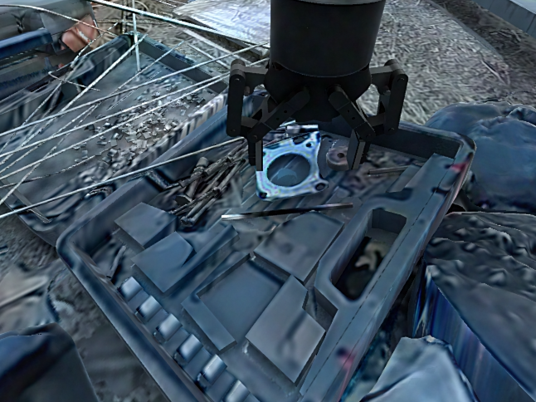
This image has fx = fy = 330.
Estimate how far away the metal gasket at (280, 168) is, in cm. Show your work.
Real span ≈ 6.8 cm
Opposite edges: (255, 173), (316, 162)
Span in pixels = √((316 - 255)² + (173 - 162)²) = 62 px
Distance from the camera = focal length × real span / span in pixels = 330 × 6.8 / 62 = 36.2 cm
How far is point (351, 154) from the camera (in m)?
0.315
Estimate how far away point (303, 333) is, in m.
0.235
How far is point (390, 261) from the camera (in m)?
0.242
